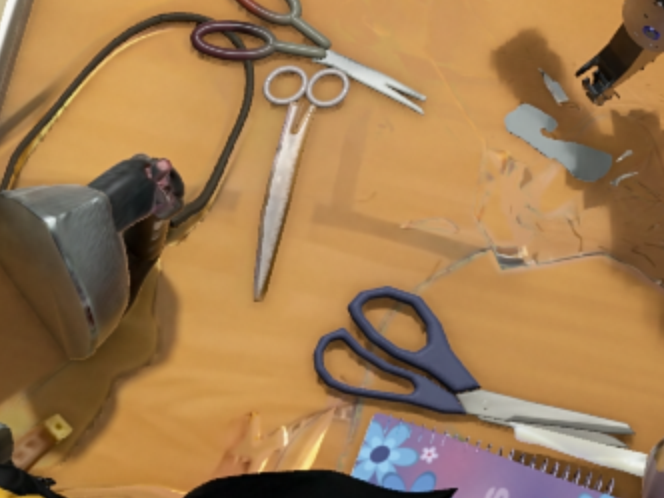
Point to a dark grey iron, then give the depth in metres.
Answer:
(81, 279), 1.890 metres

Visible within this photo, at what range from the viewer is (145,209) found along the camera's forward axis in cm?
191.9

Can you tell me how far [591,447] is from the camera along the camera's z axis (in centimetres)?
207.0

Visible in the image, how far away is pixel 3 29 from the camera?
204.3cm

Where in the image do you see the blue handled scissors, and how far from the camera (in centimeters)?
(451, 375), 208.7 centimeters

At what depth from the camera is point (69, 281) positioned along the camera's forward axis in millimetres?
1900

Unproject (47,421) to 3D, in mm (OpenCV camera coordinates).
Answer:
(-215, 130, 2052)

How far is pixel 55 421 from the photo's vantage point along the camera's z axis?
2.053 m

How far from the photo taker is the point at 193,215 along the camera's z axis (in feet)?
6.855

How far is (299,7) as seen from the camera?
2149 mm

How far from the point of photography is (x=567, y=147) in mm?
2154
